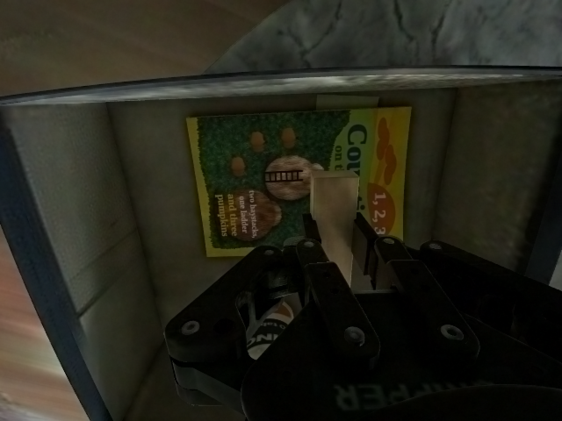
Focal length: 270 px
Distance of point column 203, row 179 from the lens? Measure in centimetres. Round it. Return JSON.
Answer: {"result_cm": 25}
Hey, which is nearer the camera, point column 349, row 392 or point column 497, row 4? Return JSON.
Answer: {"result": "point column 349, row 392"}
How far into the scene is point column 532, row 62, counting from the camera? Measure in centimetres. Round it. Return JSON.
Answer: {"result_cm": 23}
